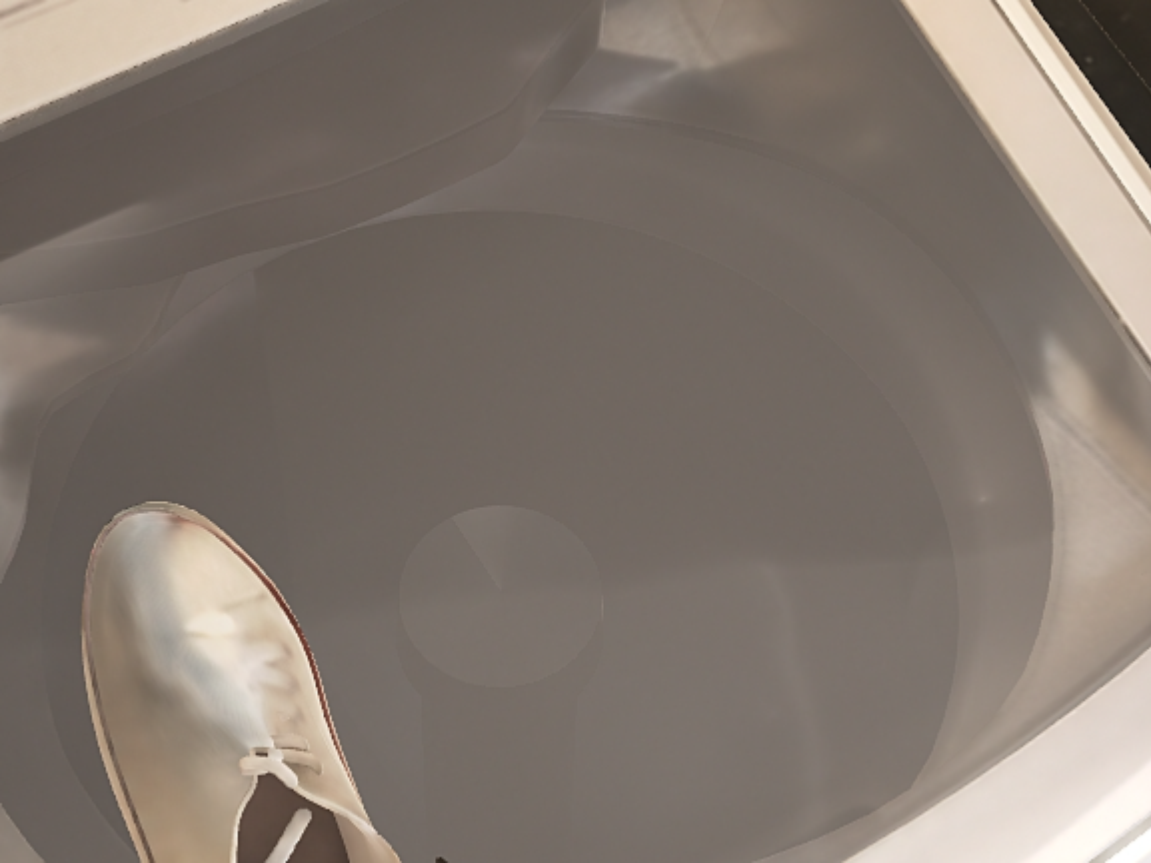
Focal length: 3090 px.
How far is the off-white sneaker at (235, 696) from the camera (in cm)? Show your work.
Physical size ≈ 7.8 cm
Edge pixels: (102, 753), (315, 663)
Size in the image = √((315 - 102)² + (753 - 663)²) = 231 px
Distance = focal length × physical size / size in the image = 3090 × 7.8 / 231 = 104.3 cm
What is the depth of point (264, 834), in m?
1.056
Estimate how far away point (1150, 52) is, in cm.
145.9
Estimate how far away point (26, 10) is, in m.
1.172
